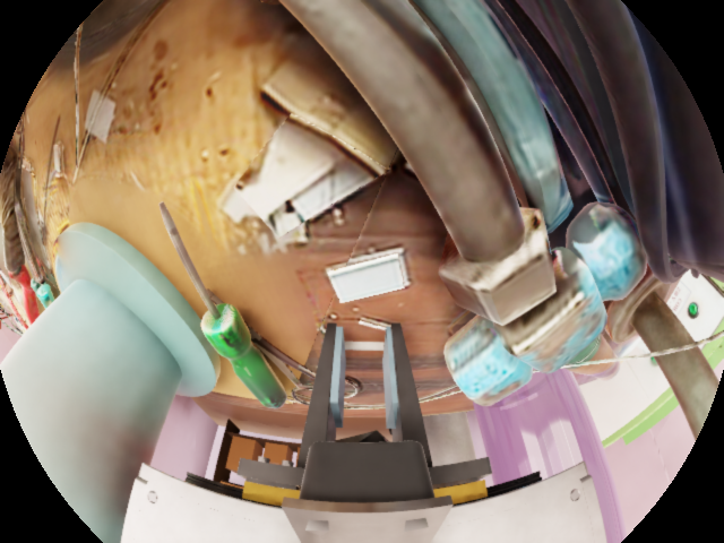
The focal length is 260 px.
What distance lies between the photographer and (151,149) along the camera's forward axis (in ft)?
0.22

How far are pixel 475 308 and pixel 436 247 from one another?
2.9 cm

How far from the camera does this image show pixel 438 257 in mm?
97

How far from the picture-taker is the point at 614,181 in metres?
0.07

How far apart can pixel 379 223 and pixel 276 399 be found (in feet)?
0.38

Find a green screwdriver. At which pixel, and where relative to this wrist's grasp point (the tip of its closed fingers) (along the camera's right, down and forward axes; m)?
(243, 354), offset (-0.053, 0.001, -0.020)

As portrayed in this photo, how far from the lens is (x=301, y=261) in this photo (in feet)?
0.31

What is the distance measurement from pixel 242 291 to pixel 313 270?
0.04 m

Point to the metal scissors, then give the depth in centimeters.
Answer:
[279, 359], 12.8 centimeters

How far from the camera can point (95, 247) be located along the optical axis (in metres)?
0.08

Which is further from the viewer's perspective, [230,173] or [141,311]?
[141,311]

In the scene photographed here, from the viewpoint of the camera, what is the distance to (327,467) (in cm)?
3.8

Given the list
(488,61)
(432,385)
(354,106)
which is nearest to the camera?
(488,61)

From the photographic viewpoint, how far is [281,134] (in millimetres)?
66

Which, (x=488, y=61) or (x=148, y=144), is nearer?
(x=488, y=61)

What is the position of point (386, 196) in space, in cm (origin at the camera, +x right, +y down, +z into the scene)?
(0.8, -2.5, 8.3)

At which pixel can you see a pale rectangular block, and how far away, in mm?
(372, 270), 96 mm

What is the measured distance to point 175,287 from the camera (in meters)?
0.10

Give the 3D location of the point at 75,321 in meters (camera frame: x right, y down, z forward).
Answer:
(-0.133, 0.023, 0.064)

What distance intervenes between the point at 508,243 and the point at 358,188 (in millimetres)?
47
